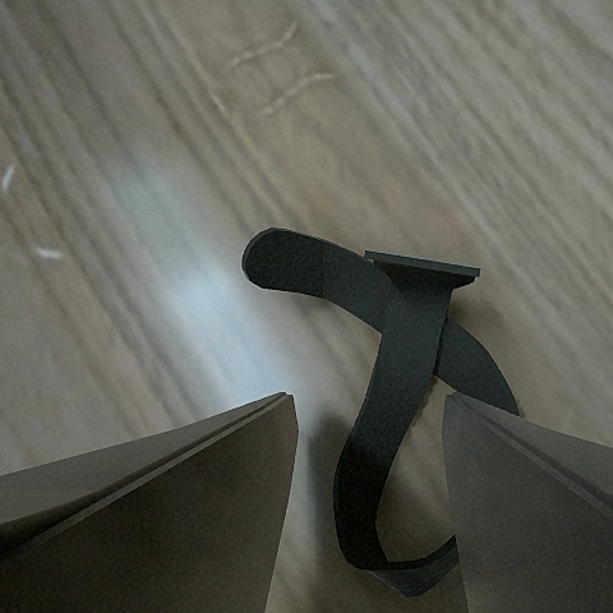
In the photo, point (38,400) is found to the left of the gripper.
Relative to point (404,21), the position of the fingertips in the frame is lower.
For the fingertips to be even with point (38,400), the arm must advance 0.4in.
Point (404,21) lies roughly 3.9in from the fingertips.
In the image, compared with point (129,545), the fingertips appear higher.
